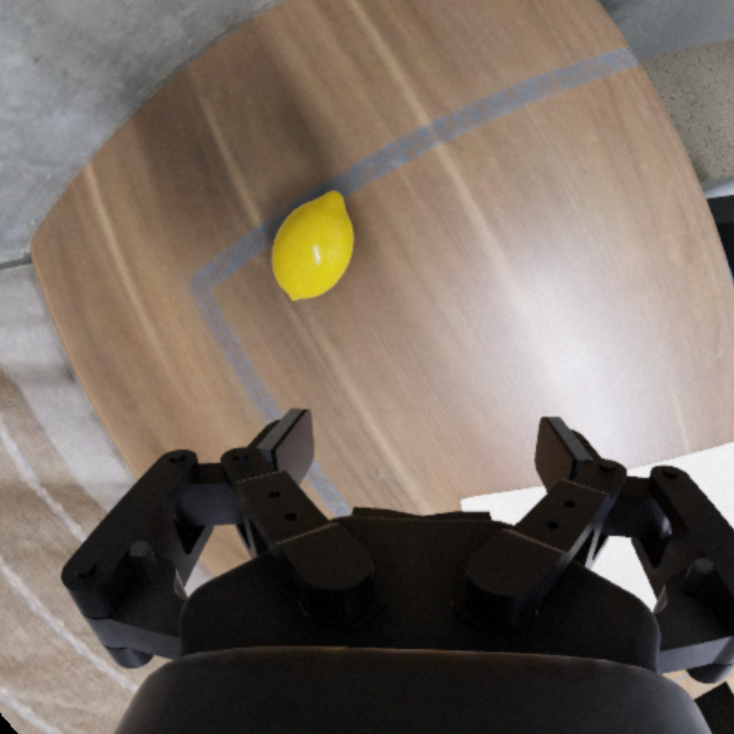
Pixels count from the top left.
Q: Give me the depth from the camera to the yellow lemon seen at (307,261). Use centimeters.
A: 27.9 cm
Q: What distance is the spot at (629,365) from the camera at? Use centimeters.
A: 31.3 cm
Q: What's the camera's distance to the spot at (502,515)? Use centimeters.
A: 37.7 cm
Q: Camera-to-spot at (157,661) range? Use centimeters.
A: 34.0 cm
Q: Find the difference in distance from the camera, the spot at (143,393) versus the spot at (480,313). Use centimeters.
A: 8.8 cm
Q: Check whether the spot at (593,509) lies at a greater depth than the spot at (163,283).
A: no
